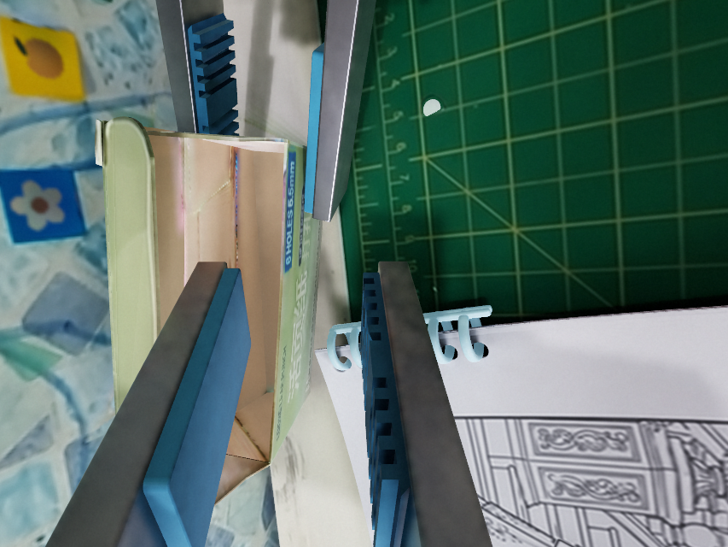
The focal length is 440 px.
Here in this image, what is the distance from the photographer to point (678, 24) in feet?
0.354

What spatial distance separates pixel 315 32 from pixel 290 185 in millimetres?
74

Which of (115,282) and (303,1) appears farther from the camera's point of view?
(303,1)

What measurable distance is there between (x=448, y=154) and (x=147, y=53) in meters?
0.119

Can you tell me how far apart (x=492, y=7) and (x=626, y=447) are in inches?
4.93

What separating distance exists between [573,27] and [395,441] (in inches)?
4.57

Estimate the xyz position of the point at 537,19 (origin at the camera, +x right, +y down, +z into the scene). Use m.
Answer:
(0.046, -0.068, 0.121)

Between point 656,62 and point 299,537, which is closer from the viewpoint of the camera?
point 656,62

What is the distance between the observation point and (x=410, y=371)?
6.5 cm

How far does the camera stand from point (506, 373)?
13.1 centimetres

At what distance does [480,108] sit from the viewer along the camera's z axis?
0.430ft

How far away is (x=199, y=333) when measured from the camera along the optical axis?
0.070m

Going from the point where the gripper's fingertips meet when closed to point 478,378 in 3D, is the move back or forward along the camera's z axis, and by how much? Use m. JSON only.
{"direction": "forward", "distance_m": 0.041}

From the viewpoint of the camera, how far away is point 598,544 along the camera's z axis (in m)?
0.129

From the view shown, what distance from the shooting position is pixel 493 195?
13.3cm

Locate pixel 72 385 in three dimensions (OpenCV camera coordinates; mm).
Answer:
(-93, 36, 134)

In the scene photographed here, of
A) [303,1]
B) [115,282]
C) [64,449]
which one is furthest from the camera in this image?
[303,1]

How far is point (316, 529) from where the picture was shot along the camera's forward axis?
0.189 meters

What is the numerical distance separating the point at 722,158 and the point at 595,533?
0.342 ft

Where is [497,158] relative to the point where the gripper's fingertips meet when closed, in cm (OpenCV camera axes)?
(5.2, -4.1, 3.6)

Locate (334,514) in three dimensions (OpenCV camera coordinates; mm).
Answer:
(-13, 101, 183)

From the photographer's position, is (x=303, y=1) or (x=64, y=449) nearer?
(x=64, y=449)

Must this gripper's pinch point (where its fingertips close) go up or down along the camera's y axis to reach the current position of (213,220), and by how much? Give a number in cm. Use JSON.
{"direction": "up", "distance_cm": 2.4}

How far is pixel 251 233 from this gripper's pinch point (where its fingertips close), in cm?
7.8

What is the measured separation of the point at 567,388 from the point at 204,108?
12.8 centimetres

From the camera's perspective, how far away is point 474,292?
0.139 m

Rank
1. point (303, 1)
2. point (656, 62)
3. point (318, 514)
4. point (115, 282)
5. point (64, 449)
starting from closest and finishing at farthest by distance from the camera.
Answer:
1. point (115, 282)
2. point (656, 62)
3. point (64, 449)
4. point (303, 1)
5. point (318, 514)
